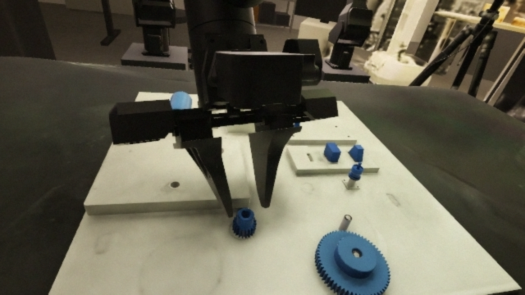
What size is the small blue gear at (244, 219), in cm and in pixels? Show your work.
True size ≈ 2.7 cm
Edge pixels: (242, 238), (246, 208)
Size in the image = √((246 − 242)² + (238 − 208)²) = 30 px
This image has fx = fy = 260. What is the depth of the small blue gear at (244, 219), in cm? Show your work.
Depth = focal length × true size / size in the image = 260 × 2.7 / 30 = 23.4 cm
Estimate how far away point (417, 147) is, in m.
0.44
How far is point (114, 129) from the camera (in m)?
0.17
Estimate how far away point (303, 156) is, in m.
0.35
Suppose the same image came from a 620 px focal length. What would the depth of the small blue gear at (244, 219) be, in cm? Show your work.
Depth = focal length × true size / size in the image = 620 × 2.7 / 30 = 55.8 cm
